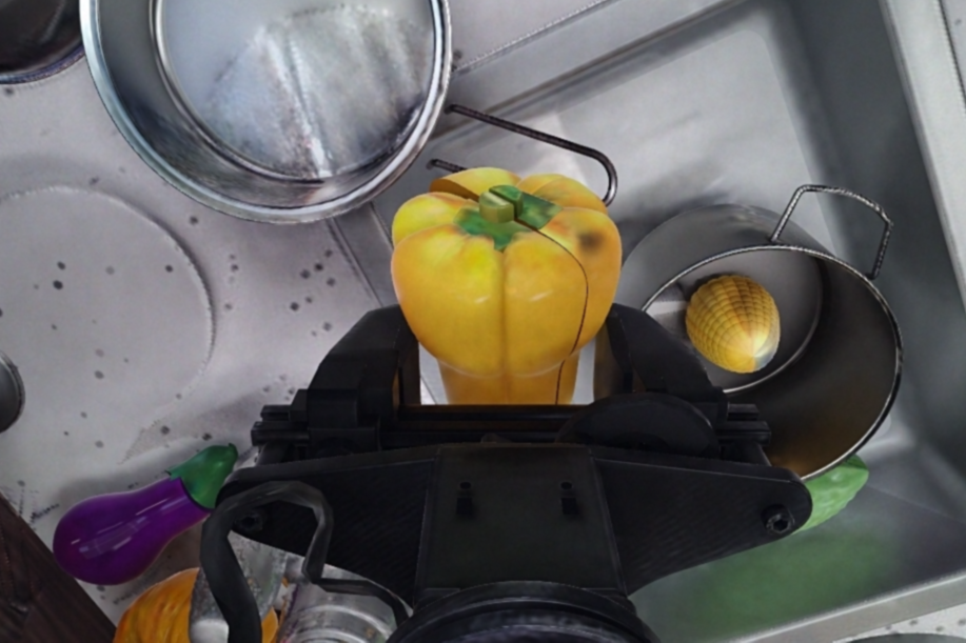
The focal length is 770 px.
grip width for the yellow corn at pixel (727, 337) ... 3.6 centimeters
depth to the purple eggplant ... 27.6 centimeters
